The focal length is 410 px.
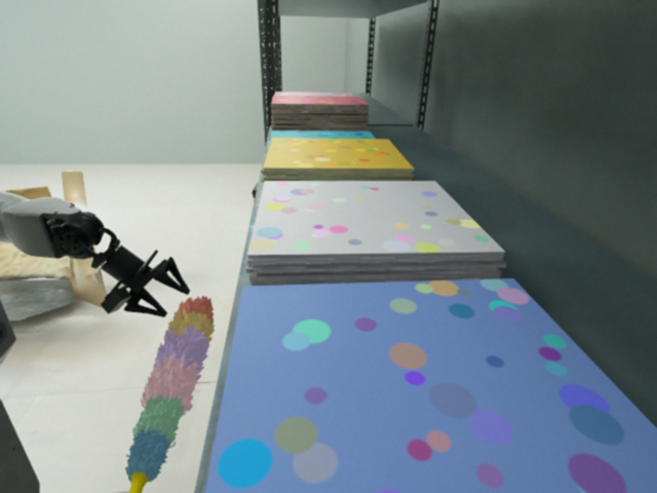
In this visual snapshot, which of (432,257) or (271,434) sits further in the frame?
(432,257)

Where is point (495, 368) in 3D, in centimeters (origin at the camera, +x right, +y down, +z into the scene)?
(13.0, 9.5, 31.8)

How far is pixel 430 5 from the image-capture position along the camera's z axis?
4.959 ft

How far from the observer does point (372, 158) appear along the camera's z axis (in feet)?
2.74

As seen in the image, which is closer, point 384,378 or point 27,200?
point 384,378

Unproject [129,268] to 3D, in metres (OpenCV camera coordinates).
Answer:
(-0.373, 0.041, 0.764)

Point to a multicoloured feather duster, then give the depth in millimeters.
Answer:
(152, 435), 623 millimeters

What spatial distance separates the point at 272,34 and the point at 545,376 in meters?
1.53

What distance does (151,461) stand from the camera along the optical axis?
59.4 cm

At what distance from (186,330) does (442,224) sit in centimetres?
54.1

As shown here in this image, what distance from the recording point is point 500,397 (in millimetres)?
291

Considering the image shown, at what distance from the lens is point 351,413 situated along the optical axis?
276 mm

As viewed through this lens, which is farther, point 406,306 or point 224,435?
point 406,306

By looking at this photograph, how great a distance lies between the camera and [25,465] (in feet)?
2.35

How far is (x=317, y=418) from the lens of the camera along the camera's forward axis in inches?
10.69

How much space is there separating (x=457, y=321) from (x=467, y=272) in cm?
10.7

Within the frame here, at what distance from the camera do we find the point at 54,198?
796mm

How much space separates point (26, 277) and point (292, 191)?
2.01 meters
